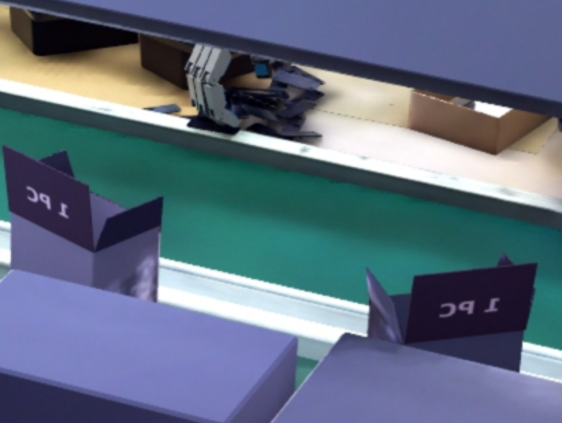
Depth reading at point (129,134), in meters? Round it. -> 4.5
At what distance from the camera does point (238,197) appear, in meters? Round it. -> 4.3
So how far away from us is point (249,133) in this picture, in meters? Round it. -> 4.4
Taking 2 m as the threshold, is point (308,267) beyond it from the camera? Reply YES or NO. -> YES
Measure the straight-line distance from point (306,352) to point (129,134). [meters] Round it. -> 0.8
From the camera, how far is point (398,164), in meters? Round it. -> 4.4
